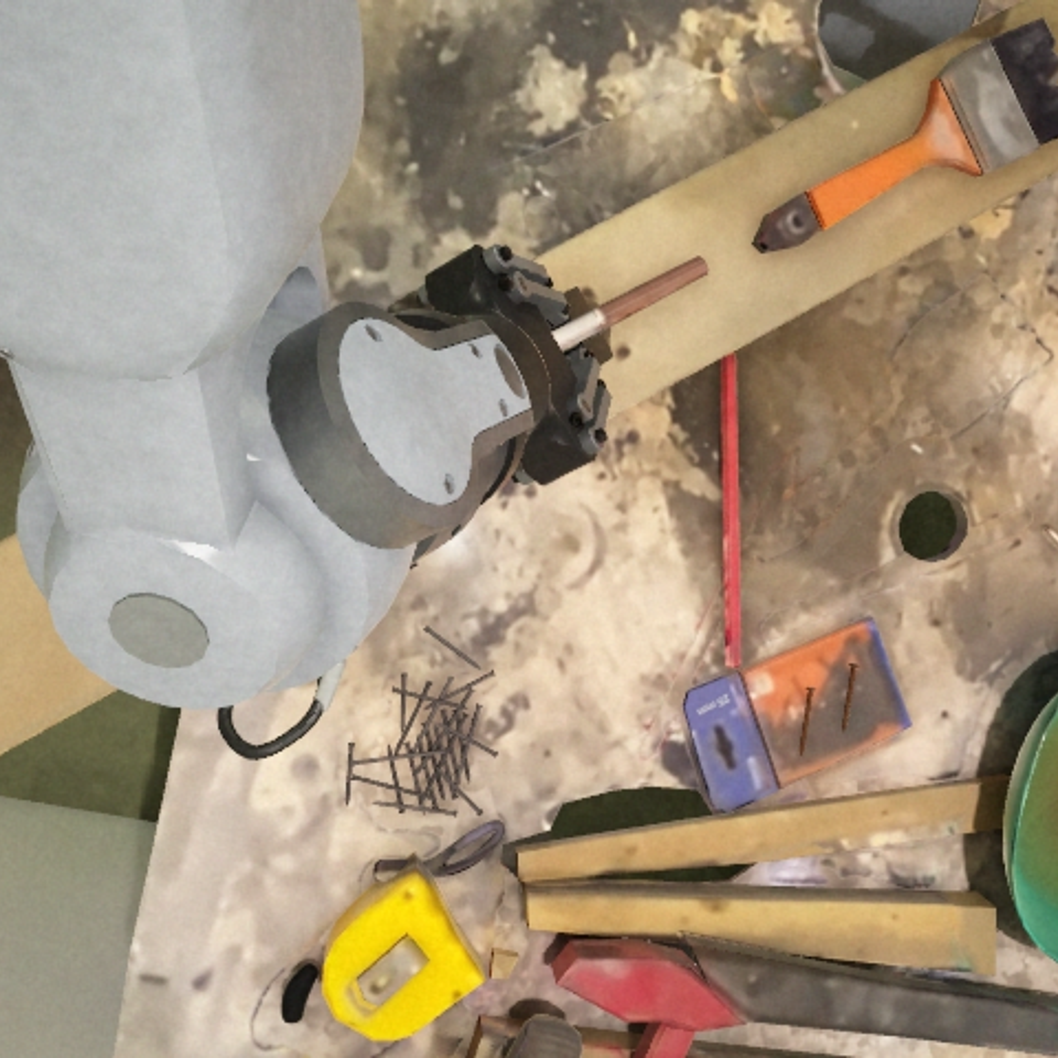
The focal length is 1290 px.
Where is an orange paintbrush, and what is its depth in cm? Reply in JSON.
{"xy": [995, 113], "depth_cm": 63.4}
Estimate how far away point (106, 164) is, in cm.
21.5
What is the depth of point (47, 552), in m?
0.287
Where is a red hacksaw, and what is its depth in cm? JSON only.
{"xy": [979, 1012], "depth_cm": 67.0}
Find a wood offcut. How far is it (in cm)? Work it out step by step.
Position in the image: (882, 913)
Edge pixels: (522, 887), (996, 934)
Span in pixels = √((996 - 522)² + (934 - 887)²) = 476 px
Physical span ≈ 25.2 cm
Depth = focal length × physical span / span in pixels = 1290 × 25.2 / 476 = 68.3 cm
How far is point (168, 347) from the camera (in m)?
0.239
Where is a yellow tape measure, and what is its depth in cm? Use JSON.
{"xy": [397, 990], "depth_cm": 61.0}
